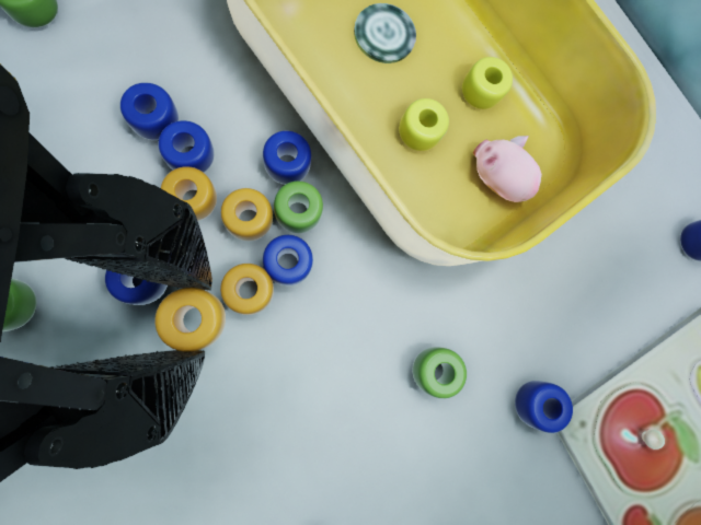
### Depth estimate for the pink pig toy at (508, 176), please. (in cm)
Looks like 25.2 cm.

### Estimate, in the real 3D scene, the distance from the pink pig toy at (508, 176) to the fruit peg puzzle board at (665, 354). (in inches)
Best guess: 6.0 in.

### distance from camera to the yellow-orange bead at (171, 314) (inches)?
The camera is 7.1 in from the yellow-orange bead at (171, 314).

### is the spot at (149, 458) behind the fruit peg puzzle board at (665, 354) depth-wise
No

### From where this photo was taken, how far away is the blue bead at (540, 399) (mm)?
Roughly 241 mm from the viewpoint.

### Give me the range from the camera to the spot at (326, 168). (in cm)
It's roughly 26.4 cm from the lens.

